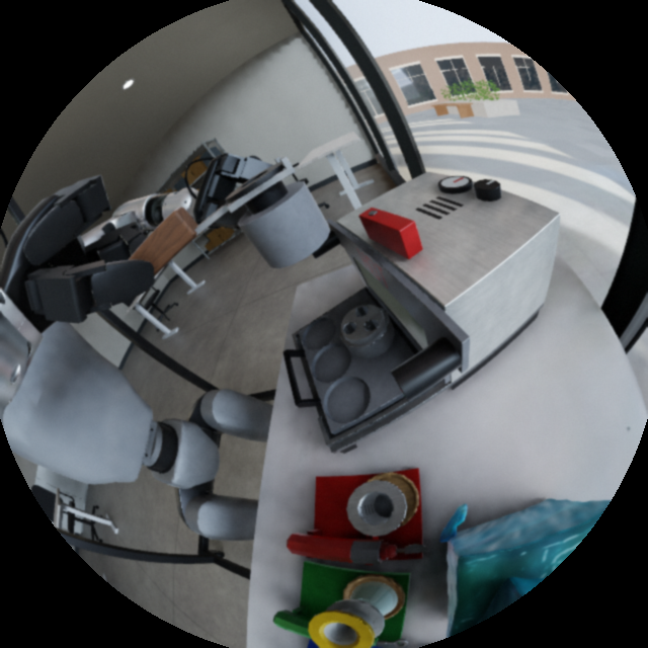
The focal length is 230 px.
From where the picture was taken, the dark grey flanged cylinder at (271, 227) is about 0.111 meters away.
A string stretched from the silver metal box at (402, 245) to the surface at (145, 285) would measure 0.155 meters.
Behind the silver metal box at (402, 245), at a greater camera distance, sits the rack at (340, 355), by 0.103 meters.
Depth-wise, the surface at (204, 367) exceeds the surface at (91, 353) by 1.649 meters.
